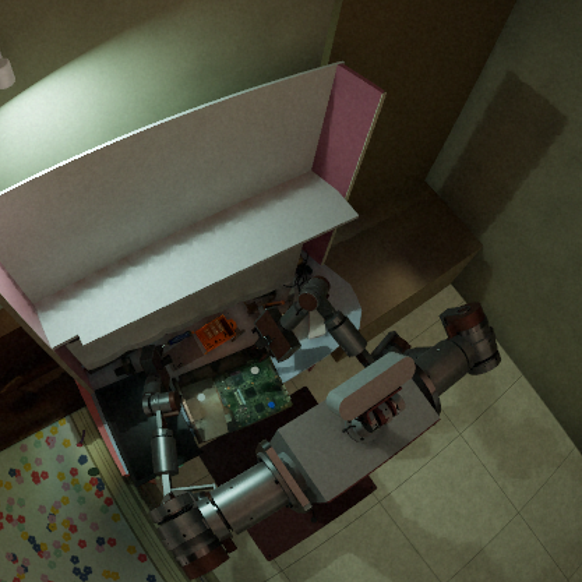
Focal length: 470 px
Query: Which is closer to the camera if you compare the spot at column 295, row 445 and the spot at column 147, row 292?
Result: The spot at column 295, row 445
Query: How far away from the viewer does the spot at column 103, row 561 sit?
Result: Approximately 1.34 m
Query: What's the distance from my viewpoint to the spot at column 217, row 284?
Result: Approximately 1.31 m
Query: Estimate the camera's range to the spot at column 10, row 342.
Result: Approximately 1.31 m
